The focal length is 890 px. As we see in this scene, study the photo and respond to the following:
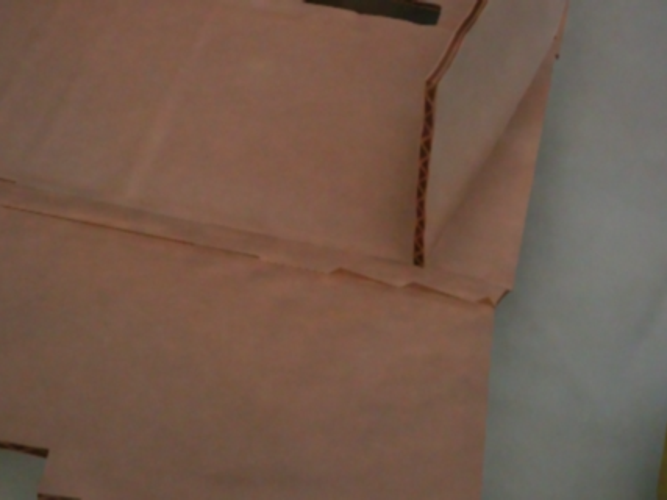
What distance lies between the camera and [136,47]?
0.124 meters

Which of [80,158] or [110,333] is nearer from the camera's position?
[110,333]

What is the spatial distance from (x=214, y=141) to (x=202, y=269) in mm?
22

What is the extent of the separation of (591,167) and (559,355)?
0.030 metres

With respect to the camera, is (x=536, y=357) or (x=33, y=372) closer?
(x=33, y=372)

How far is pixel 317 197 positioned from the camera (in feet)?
0.357

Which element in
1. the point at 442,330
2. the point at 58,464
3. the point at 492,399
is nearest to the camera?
the point at 58,464

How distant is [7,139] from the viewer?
4.53 inches

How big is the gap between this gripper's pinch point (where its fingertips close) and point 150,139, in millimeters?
42

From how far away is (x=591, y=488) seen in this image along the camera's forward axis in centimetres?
10.9

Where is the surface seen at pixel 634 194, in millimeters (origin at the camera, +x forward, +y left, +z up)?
(127, -43, 8)

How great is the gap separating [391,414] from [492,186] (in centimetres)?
3.9

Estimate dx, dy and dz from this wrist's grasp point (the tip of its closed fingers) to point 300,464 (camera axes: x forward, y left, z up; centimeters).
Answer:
(-2.7, -0.7, 0.6)

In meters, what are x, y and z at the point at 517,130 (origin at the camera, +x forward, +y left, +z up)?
(0.115, -0.024, 0.015)

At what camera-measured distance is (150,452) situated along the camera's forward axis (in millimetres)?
74

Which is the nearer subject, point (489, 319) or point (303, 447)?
point (303, 447)

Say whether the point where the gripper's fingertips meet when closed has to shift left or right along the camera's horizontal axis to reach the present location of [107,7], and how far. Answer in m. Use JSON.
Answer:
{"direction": "left", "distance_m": 0.023}

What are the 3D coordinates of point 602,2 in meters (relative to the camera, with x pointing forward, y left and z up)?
(0.143, -0.043, 0.040)

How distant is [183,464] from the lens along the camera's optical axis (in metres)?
0.073

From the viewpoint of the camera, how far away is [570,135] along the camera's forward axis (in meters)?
0.132

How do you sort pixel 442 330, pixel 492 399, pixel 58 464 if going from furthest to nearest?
pixel 492 399, pixel 442 330, pixel 58 464

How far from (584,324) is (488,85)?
4.1 cm

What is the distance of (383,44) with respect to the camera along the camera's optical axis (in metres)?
0.124

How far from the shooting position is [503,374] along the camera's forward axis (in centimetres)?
11.5

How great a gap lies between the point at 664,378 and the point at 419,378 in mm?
45

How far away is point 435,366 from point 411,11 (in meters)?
0.074

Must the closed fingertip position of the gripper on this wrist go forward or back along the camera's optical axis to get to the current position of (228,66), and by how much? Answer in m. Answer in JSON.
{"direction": "forward", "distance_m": 0.021}
